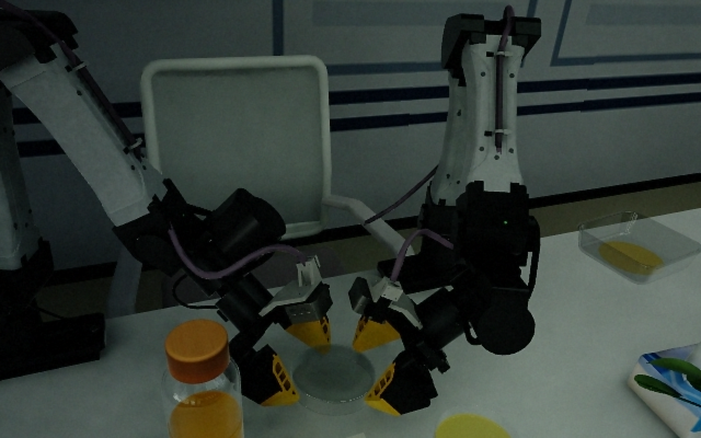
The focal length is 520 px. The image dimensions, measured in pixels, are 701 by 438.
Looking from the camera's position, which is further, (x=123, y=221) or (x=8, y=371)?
(x=8, y=371)

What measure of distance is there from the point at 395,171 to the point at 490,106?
1.77m

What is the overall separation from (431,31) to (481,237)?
67.67 inches

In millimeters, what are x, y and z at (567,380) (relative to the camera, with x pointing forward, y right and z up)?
(699, 294, -219)

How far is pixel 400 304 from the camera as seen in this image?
56.6 centimetres

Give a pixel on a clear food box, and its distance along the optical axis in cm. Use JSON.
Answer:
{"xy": [606, 238], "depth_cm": 103.7}

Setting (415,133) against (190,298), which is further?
(415,133)

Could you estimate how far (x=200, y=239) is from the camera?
1.871 ft

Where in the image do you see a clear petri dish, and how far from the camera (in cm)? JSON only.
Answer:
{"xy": [337, 381], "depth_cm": 59.9}

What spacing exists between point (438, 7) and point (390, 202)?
858mm

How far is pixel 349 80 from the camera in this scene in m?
2.04

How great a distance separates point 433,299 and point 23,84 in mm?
465

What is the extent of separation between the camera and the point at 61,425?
0.59 m

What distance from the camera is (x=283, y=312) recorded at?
0.61m

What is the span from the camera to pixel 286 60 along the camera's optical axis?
1224 mm

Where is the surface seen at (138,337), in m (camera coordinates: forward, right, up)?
(0.723, -0.297, -0.166)

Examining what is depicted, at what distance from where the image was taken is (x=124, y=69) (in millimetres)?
1721

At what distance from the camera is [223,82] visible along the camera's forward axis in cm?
120.3

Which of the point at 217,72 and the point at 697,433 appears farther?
the point at 217,72
